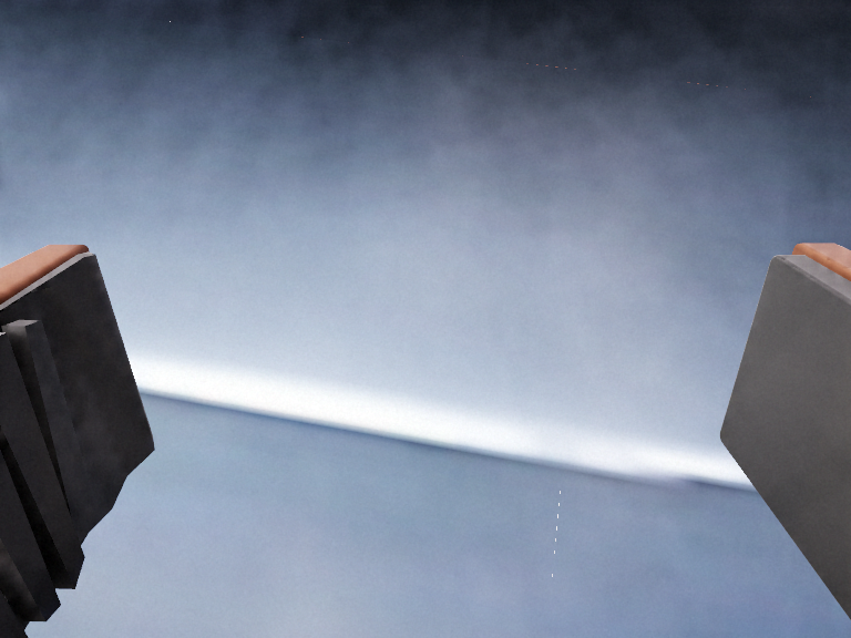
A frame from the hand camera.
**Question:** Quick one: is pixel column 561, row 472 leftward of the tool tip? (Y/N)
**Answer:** N

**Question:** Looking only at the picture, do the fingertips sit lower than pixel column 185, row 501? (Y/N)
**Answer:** N.

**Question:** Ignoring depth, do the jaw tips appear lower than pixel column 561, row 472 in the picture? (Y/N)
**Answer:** N.

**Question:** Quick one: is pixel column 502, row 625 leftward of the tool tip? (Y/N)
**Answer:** N

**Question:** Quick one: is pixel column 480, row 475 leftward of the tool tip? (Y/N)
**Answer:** N

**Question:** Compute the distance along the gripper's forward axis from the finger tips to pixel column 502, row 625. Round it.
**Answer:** It's 23 centimetres.

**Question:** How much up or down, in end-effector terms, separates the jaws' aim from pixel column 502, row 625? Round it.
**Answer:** Approximately 38 centimetres down.

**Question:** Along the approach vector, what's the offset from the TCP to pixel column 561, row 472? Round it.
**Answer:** Estimated 31 centimetres.

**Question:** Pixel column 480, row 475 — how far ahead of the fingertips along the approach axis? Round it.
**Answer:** Something like 31 centimetres.

